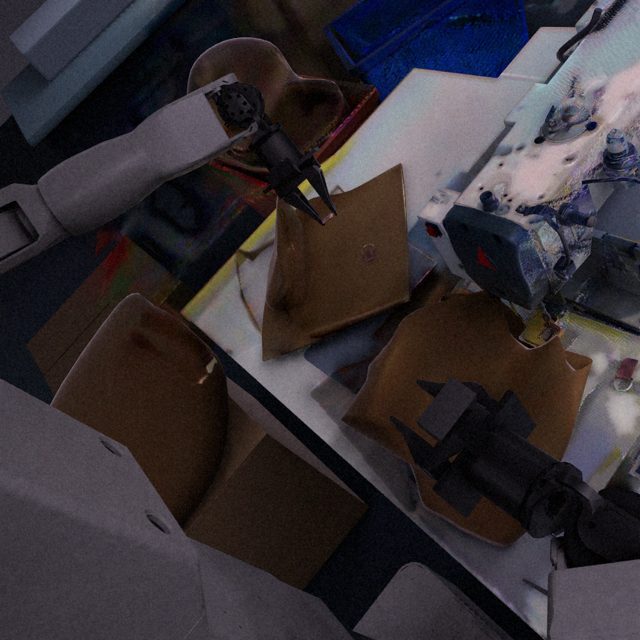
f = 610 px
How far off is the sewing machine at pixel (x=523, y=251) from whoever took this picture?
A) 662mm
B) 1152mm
A)
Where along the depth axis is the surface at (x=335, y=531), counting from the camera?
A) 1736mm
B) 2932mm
A)
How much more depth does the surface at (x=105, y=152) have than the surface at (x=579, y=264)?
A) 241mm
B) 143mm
B)
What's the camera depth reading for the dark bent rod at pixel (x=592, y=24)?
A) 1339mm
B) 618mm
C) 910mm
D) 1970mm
C)
